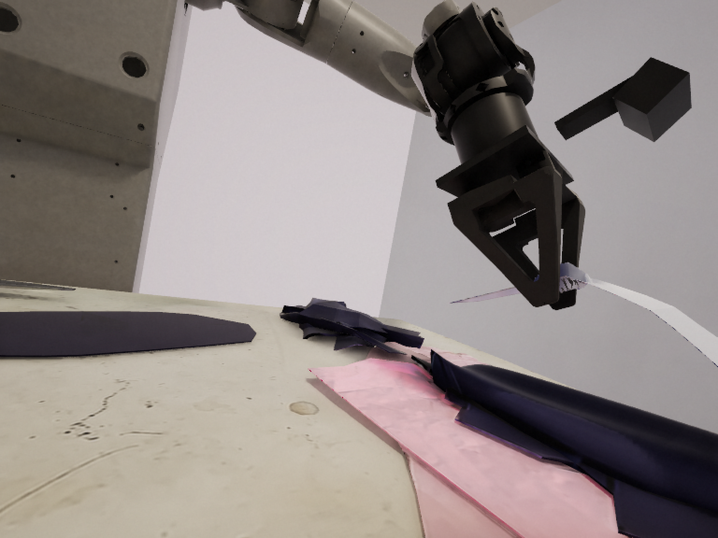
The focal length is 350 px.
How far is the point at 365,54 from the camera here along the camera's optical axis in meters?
0.63

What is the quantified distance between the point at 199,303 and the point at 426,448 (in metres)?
0.37

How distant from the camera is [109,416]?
0.15m

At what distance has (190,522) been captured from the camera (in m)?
0.11

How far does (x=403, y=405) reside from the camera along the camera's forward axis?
0.21m

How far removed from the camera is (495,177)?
0.812 ft

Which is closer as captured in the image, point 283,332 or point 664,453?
point 664,453

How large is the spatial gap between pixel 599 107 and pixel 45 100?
22.32 inches

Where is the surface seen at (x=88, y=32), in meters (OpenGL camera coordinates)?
(-0.315, 0.276, -0.403)

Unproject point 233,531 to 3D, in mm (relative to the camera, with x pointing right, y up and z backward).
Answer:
(-38, -80, -105)

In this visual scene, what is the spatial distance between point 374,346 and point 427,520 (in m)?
0.26

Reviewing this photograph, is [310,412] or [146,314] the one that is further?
[146,314]

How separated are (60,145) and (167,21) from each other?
0.692 feet

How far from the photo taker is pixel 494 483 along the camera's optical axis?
0.15 m

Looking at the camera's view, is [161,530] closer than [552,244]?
Yes

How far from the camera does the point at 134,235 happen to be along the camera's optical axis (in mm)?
494

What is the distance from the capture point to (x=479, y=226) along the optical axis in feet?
0.75
